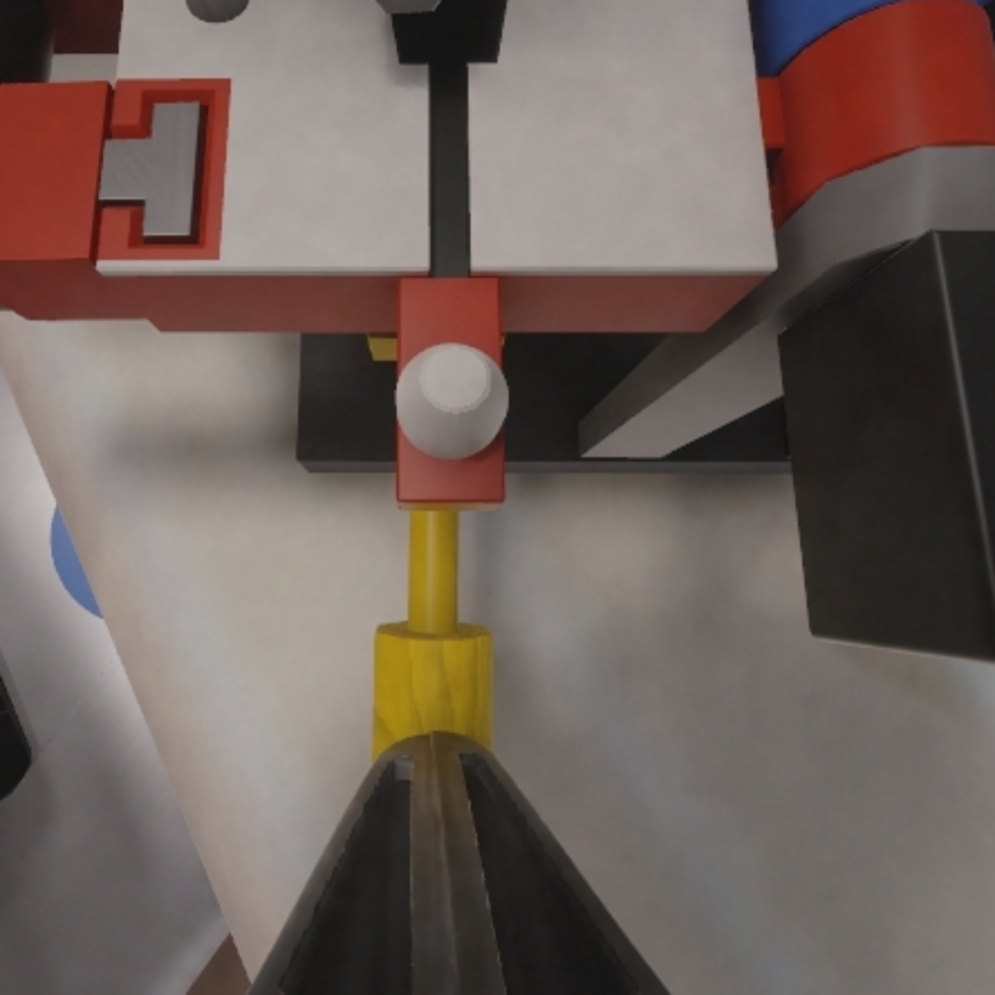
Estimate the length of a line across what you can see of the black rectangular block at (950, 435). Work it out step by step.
Actual span ≈ 3.2 cm
Endpoints: (950, 228), (950, 658)
Apparent span = 658 − 228 = 430 px
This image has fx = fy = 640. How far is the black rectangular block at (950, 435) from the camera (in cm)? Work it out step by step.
Depth = focal length × actual span ÷ apparent span = 640 × 3.2 ÷ 430 = 4.8 cm
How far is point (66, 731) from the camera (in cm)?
31.9
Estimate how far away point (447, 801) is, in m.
0.069
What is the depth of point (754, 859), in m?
0.143
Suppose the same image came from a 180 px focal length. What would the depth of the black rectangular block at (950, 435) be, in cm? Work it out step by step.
Depth = focal length × actual span ÷ apparent span = 180 × 3.2 ÷ 430 = 1.3 cm
